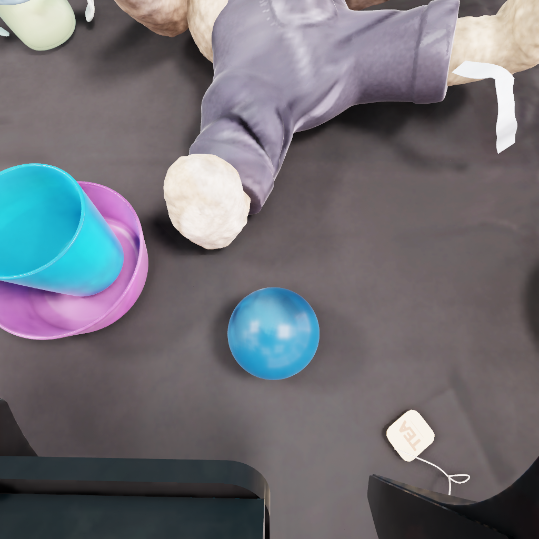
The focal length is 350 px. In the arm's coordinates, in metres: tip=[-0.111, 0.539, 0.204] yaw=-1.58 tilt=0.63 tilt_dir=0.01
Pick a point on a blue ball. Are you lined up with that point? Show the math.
Blue ball: at (278, 324)
Going straight down, the gripper lands at: (278, 441)
Error right in the image ≈ -0.001 m
Error up in the image ≈ 0.073 m
Image right, in the arm's axes = (cos(yaw), sin(yaw)) = (cos(-1.58), sin(-1.58)) = (-0.009, -1.000)
Image up, in the arm's axes = (-sin(yaw), cos(yaw)) = (1.000, -0.009)
Move = error right * image right + error up * image up = -0.001 * (-0.009, -1.000) + 0.073 * (1.000, -0.009) = (0.073, 0.000) m
New position = tip + move = (-0.111, 0.539) + (0.073, 0.000) = (-0.038, 0.539) m
Length of the move = sqrt(0.073^2 + 0.000^2) = 0.073 m
Lined up (within 0.02 m)? 0.073 >= 0.02, so no
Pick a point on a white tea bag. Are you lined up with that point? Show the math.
White tea bag: at (411, 431)
Going straight down, the gripper lands at: (278, 441)
Error right in the image ≈ 0.092 m
Error up in the image ≈ 0.009 m
Image right, in the arm's axes = (cos(yaw), sin(yaw)) = (cos(-1.58), sin(-1.58)) = (-0.009, -1.000)
Image up, in the arm's axes = (-sin(yaw), cos(yaw)) = (1.000, -0.009)
Move = error right * image right + error up * image up = 0.092 * (-0.009, -1.000) + 0.009 * (1.000, -0.009) = (0.008, -0.092) m
New position = tip + move = (-0.111, 0.539) + (0.008, -0.092) = (-0.103, 0.447) m
Length of the move = sqrt(0.008^2 + (-0.092)^2) = 0.092 m
Lined up (within 0.02 m)? 0.092 >= 0.02, so no
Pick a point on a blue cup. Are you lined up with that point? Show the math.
Blue cup: at (60, 240)
Going straight down, the gripper lands at: (278, 441)
Error right in the image ≈ -0.176 m
Error up in the image ≈ 0.145 m
Image right, in the arm's axes = (cos(yaw), sin(yaw)) = (cos(-1.58), sin(-1.58)) = (-0.009, -1.000)
Image up, in the arm's axes = (-sin(yaw), cos(yaw)) = (1.000, -0.009)
Move = error right * image right + error up * image up = -0.176 * (-0.009, -1.000) + 0.145 * (1.000, -0.009) = (0.147, 0.175) m
New position = tip + move = (-0.111, 0.539) + (0.147, 0.175) = (0.036, 0.714) m
Length of the move = sqrt(0.147^2 + 0.175^2) = 0.229 m
Lined up (within 0.02 m)? 0.229 >= 0.02, so no
